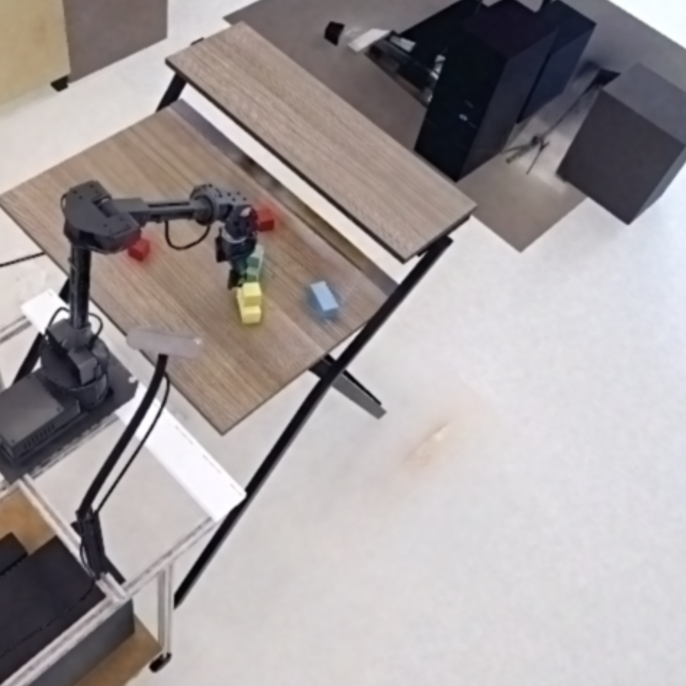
(1) Is the surface at [94, 374] more remote from the camera than the surface at [161, 124]? Yes or no?
Solution: no
(2) I'm checking: the surface at [144, 319] further than 3 m from the camera? Yes or no?
Solution: no
(3) how far is it the surface at [161, 124] to the surface at [319, 350]
Solution: about 0.60 m
